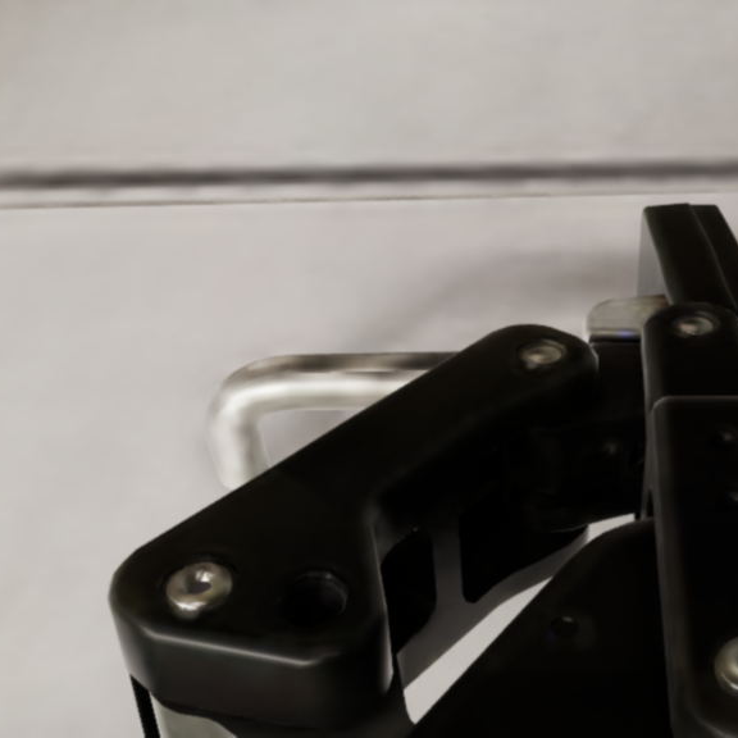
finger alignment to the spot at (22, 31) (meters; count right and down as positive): (-0.150, -0.001)
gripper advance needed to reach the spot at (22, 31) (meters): 0.146
